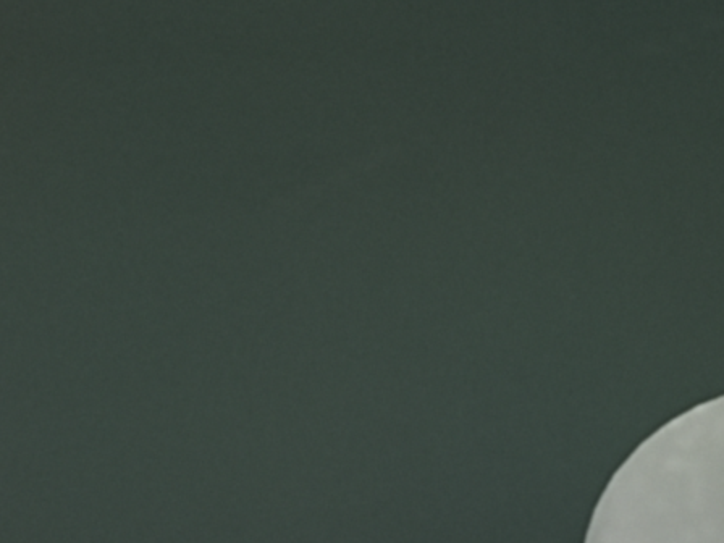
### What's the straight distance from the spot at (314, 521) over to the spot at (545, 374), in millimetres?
290 mm.

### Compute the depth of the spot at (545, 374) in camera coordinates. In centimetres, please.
194.7 cm.

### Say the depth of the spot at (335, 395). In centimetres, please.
193.3 cm.

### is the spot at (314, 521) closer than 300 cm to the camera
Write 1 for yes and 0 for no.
1

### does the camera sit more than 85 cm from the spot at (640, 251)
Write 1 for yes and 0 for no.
1

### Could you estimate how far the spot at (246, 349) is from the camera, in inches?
78.3 in.

